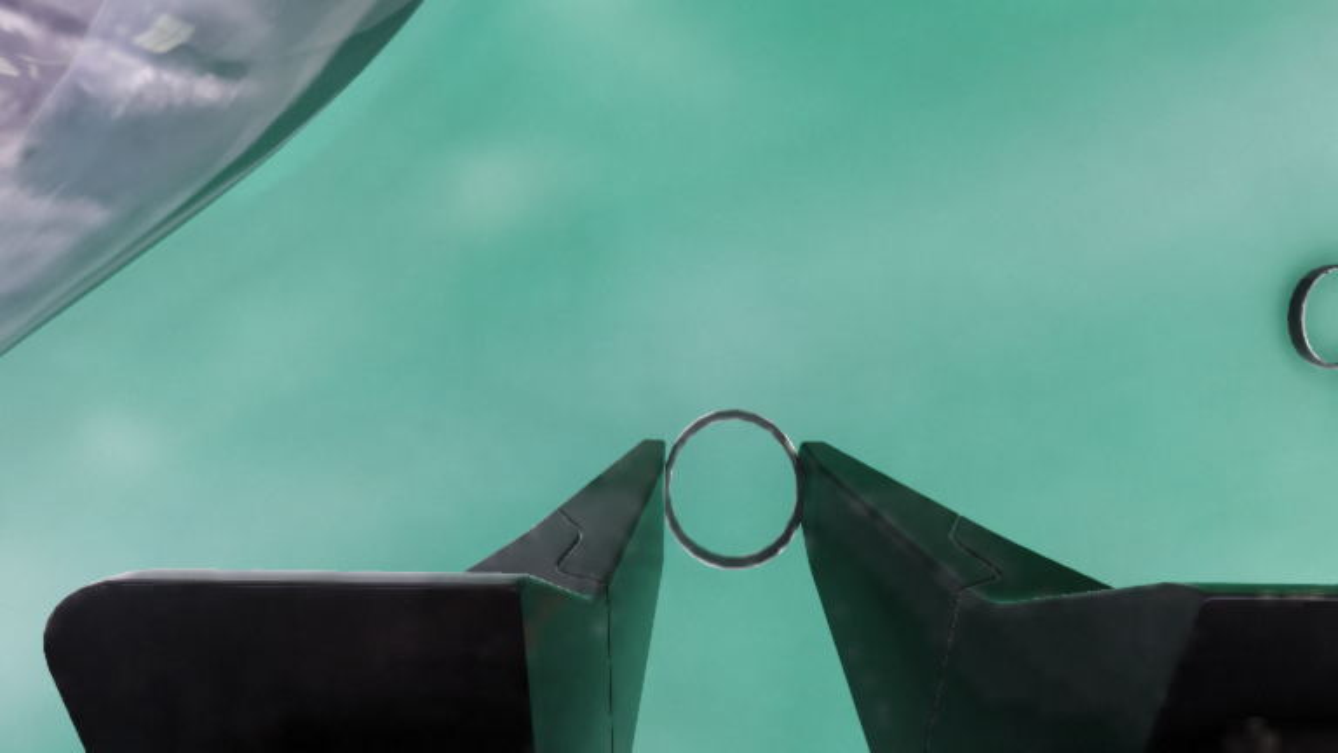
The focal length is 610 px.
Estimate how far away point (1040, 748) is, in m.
0.05
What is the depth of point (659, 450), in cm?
10.0
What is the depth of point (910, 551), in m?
0.07
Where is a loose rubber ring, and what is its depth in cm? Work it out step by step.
Location: (723, 560)
Edges: (735, 407), (735, 569)
Span in the image = 569 − 407 = 162 px
Physical span ≈ 2.9 cm
Distance = focal length × physical span / span in the image = 610 × 2.9 / 162 = 10.9 cm
